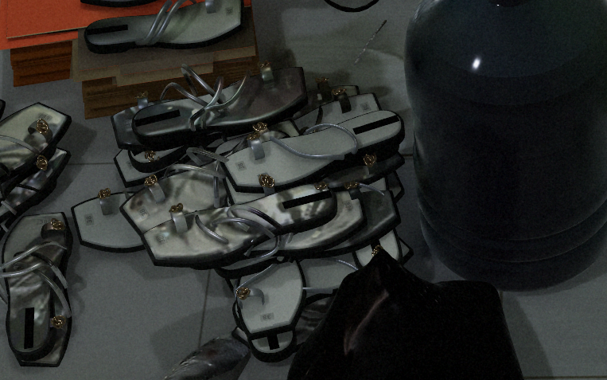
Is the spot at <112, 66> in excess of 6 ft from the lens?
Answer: yes
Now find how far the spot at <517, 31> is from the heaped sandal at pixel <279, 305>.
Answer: roughly 1.6 ft
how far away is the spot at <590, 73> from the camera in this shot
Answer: roughly 7.6 ft
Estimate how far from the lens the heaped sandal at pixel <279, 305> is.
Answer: roughly 8.2 ft
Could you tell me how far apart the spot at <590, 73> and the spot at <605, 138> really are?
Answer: roughly 0.4 ft
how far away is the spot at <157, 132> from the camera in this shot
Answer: roughly 8.9 ft
